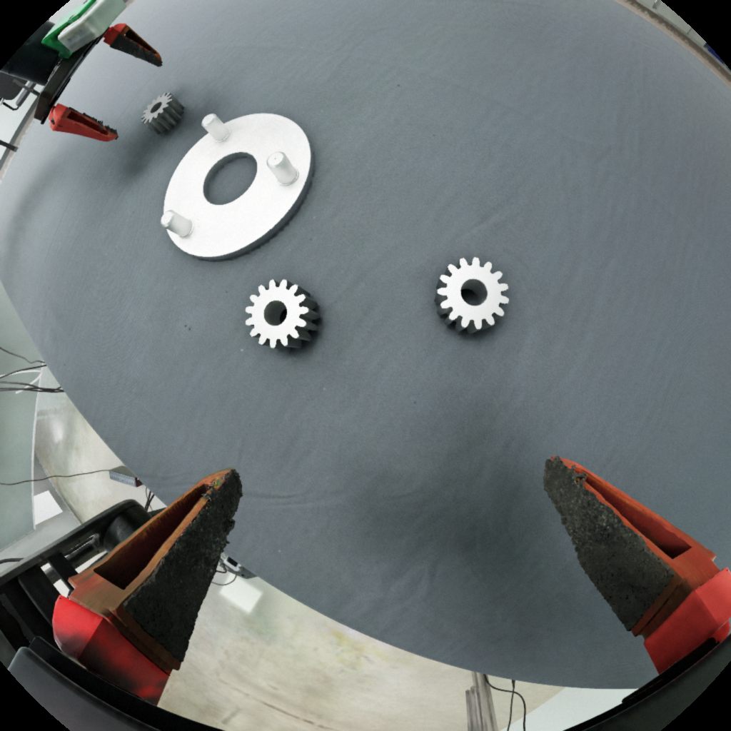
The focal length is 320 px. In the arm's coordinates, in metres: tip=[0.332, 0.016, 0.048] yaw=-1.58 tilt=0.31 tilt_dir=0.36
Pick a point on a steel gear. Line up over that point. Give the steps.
Steel gear: at (298, 305)
Spot straight below the gripper: (405, 426)
Error right in the picture ≈ -0.060 m
Error up in the picture ≈ 0.076 m
Picture right, in the arm's axes = (cos(yaw), sin(yaw)) = (cos(-1.58), sin(-1.58)) = (-0.009, -1.000)
Picture up, in the arm's axes = (-sin(yaw), cos(yaw)) = (1.000, -0.009)
Move = error right × picture right + error up × picture up = -0.060 × (-0.009, -1.000) + 0.076 × (1.000, -0.009) = (0.077, 0.059) m
Target = tip + move = (0.332, 0.016) + (0.077, 0.059) = (0.409, 0.075) m
Distance to move = √(0.077² + 0.059²) = 0.097 m
Lined up to begin with (within 0.02 m)? 0.097 ≥ 0.02, so no
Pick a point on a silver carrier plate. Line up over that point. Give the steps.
Silver carrier plate: at (191, 226)
Spot straight below the gripper: (405, 426)
Error right in the picture ≈ -0.159 m
Error up in the picture ≈ 0.152 m
Picture right, in the arm's axes = (cos(yaw), sin(yaw)) = (cos(-1.58), sin(-1.58)) = (-0.009, -1.000)
Picture up, in the arm's axes = (-sin(yaw), cos(yaw)) = (1.000, -0.009)
Move = error right × picture right + error up × picture up = -0.159 × (-0.009, -1.000) + 0.152 × (1.000, -0.009) = (0.153, 0.158) m
Target = tip + move = (0.332, 0.016) + (0.153, 0.158) = (0.485, 0.174) m
Distance to move = √(0.153² + 0.158²) = 0.220 m
Lined up to begin with (within 0.02 m)? 0.220 ≥ 0.02, so no
